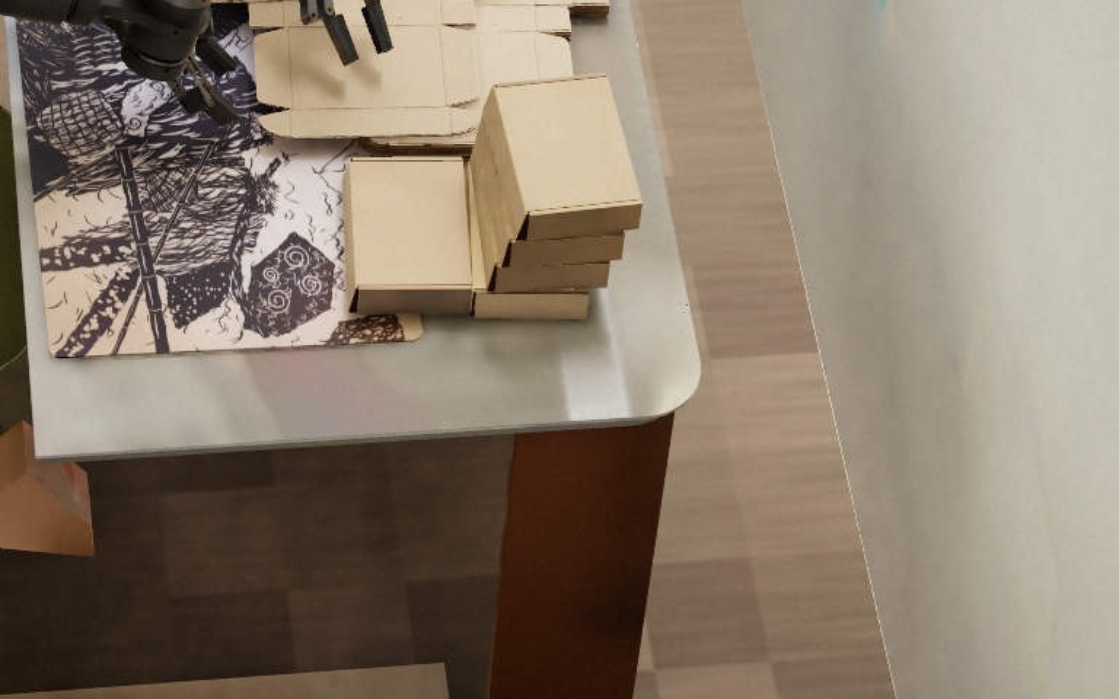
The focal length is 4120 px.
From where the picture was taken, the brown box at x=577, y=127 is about 4.34 meters away.
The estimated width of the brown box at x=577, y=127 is 0.14 meters.
